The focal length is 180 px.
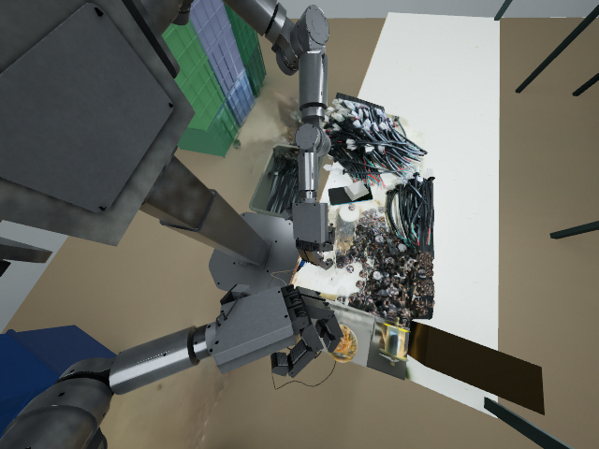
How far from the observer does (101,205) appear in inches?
10.51

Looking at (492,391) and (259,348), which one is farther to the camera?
(492,391)

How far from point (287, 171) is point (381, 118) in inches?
29.54

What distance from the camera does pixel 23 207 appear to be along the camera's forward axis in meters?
0.203

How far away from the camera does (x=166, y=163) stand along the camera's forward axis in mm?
369

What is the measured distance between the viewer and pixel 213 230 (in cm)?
56.9

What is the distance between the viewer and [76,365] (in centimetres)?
22.5

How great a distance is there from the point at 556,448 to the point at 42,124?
90.3 centimetres

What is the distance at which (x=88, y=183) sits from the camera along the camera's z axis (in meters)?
0.249

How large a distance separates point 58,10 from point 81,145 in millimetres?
140

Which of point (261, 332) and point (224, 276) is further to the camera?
point (224, 276)

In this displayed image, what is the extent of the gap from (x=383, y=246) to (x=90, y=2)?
0.741 metres

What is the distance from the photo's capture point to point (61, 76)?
8.22 inches

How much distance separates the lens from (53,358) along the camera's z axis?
1.126 metres

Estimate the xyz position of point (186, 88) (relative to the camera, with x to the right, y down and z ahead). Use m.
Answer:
(-0.846, -1.021, 1.360)

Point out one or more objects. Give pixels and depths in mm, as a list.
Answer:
- black cables (416, 229): 608 mm
- phone (337, 196): 693 mm
- dark brown box (518, 372): 382 mm
- green crate (211, 142): 1798 mm

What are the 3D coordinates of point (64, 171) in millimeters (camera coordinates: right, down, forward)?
(-291, -65, 225)

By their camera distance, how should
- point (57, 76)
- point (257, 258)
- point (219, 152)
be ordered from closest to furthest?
point (57, 76) < point (257, 258) < point (219, 152)
